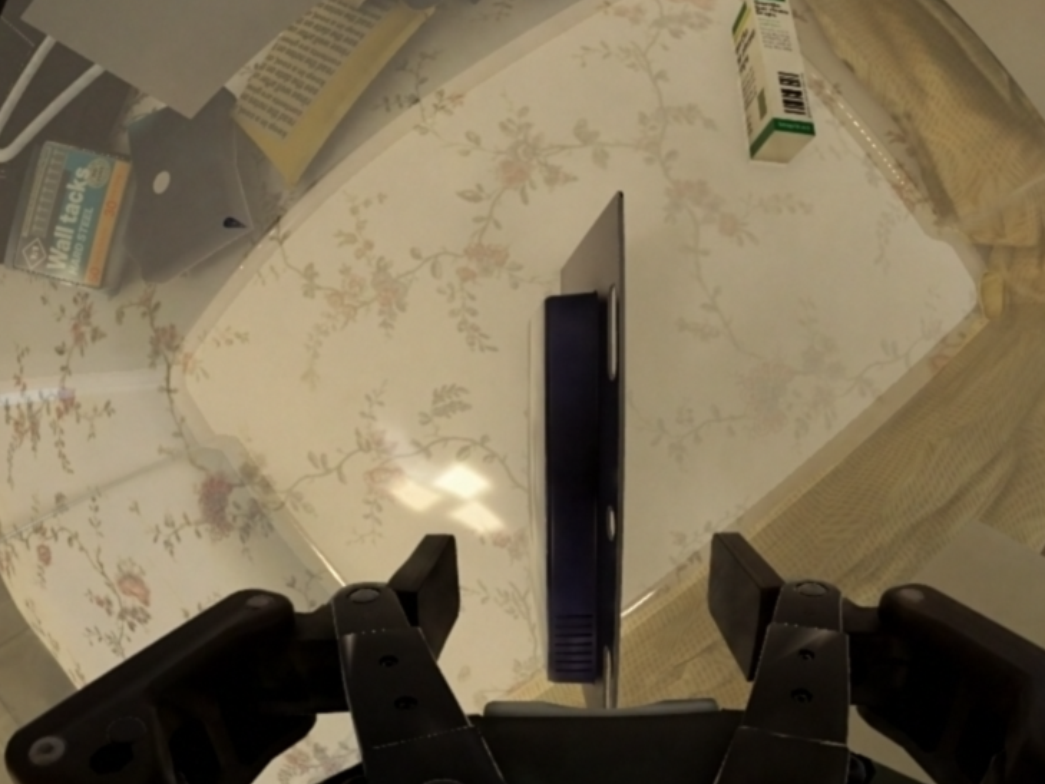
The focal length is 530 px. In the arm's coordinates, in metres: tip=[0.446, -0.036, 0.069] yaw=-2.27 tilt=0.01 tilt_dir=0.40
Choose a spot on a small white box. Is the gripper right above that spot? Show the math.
Small white box: at (763, 78)
Going straight down, the gripper lands at: (580, 517)
Error right in the picture ≈ 0.095 m
Error up in the picture ≈ 0.205 m
Picture right, in the arm's axes = (cos(yaw), sin(yaw)) = (cos(-2.27), sin(-2.27)) = (-0.644, -0.765)
Picture up, in the arm's axes = (-sin(yaw), cos(yaw)) = (0.765, -0.644)
Move = error right · picture right + error up · picture up = 0.095 · (-0.644, -0.765) + 0.205 · (0.765, -0.644) = (0.096, -0.205) m
Goal = tip + move = (0.446, -0.036) + (0.096, -0.205) = (0.542, -0.241) m
Distance to move = √(0.096² + (-0.205)²) = 0.226 m
Lined up (within 0.02 m)? 0.226 ≥ 0.02, so no
